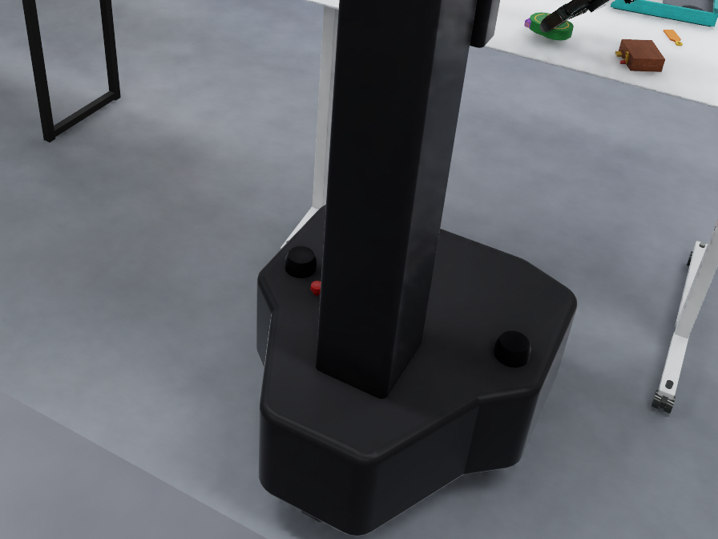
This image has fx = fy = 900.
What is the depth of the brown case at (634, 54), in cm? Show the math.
Physical size ≈ 9.0 cm
Edges: (615, 54), (663, 56)
Size in pixels = √((663 − 615)² + (56 − 54)²) = 48 px
Distance = focal length × physical size ÷ size in pixels = 900 × 9.0 ÷ 48 = 168.8 cm
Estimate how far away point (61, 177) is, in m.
2.69
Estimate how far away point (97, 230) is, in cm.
249.0
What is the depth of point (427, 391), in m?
1.66
